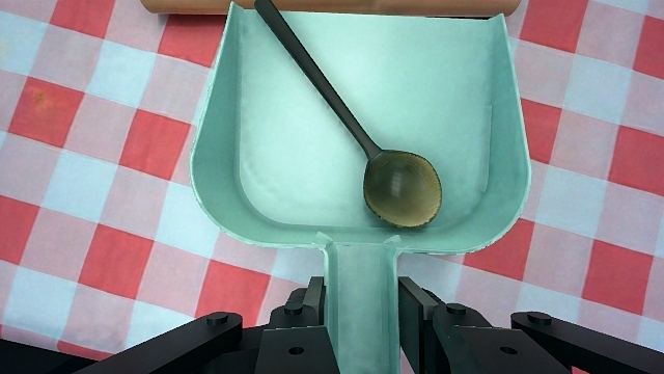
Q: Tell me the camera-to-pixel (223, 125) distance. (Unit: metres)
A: 0.127 m.
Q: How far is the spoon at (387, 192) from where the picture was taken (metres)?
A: 0.133 m.
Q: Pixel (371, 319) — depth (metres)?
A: 0.110 m.
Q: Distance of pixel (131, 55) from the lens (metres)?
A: 0.194 m.
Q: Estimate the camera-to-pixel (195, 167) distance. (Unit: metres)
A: 0.109 m.
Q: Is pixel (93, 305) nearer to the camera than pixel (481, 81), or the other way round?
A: Pixel (481, 81).
